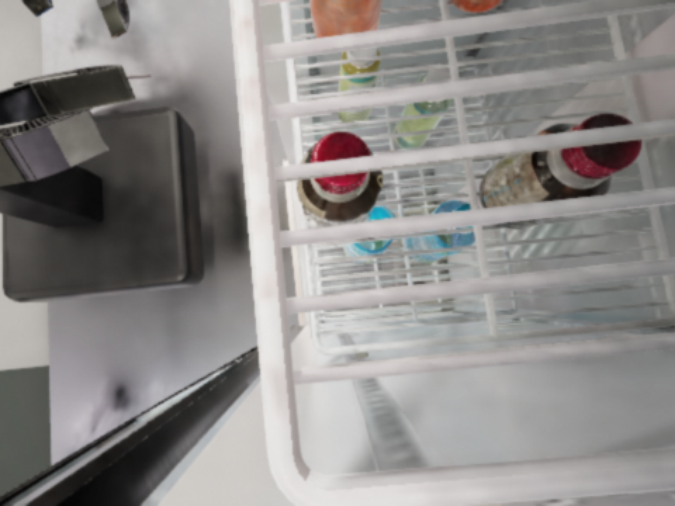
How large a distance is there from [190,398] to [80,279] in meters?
1.088

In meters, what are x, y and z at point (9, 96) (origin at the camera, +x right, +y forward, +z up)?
(-0.246, 0.271, 0.117)

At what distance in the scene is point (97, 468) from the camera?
0.152 metres

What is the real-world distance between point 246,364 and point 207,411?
15.9cm

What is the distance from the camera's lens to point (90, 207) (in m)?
1.073

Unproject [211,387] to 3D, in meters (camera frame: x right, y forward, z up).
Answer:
(-0.103, 0.308, -0.109)

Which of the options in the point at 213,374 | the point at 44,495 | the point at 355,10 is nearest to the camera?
the point at 44,495

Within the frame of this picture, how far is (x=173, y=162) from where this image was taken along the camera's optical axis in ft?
3.832

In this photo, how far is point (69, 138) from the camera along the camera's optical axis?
0.689ft

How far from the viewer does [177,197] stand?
1158 mm

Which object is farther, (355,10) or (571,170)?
(355,10)

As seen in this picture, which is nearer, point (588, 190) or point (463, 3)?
point (588, 190)

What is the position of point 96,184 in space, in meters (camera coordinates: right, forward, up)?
(-0.731, 1.114, 0.206)

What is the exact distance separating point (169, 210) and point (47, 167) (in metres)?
1.006

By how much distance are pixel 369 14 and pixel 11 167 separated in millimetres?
305

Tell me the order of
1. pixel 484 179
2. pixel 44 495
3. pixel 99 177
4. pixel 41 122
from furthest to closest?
pixel 99 177, pixel 484 179, pixel 41 122, pixel 44 495

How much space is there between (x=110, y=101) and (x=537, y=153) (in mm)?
332

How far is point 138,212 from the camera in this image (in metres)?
1.143

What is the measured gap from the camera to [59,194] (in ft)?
3.090

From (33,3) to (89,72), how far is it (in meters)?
0.209

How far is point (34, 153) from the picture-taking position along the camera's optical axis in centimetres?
20.2

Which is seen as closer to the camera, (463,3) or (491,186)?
(491,186)

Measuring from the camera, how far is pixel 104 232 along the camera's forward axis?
1133 mm
